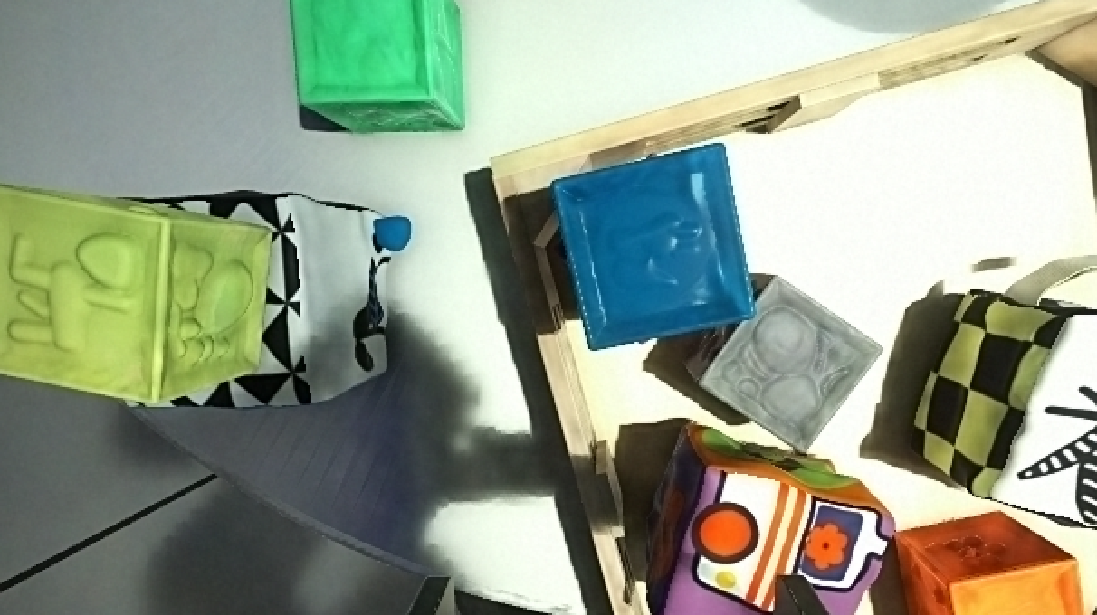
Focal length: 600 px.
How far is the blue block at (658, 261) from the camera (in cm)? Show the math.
Physical size ≈ 5.4 cm
Edges: (636, 161), (675, 334)
Apparent size = sqrt((675 - 636)^2 + (334 - 161)^2) = 177 px
Depth = focal length * physical size / apparent size = 600 * 5.4 / 177 = 18.3 cm
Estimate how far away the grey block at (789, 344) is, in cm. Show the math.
Physical size ≈ 5.3 cm
Edges: (743, 413), (819, 302)
Apparent size = sqrt((819 - 743)^2 + (413 - 302)^2) = 135 px
Depth = focal length * physical size / apparent size = 600 * 5.3 / 135 = 23.6 cm
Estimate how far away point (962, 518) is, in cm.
30.5
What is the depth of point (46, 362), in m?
0.174
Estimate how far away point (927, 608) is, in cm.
29.5
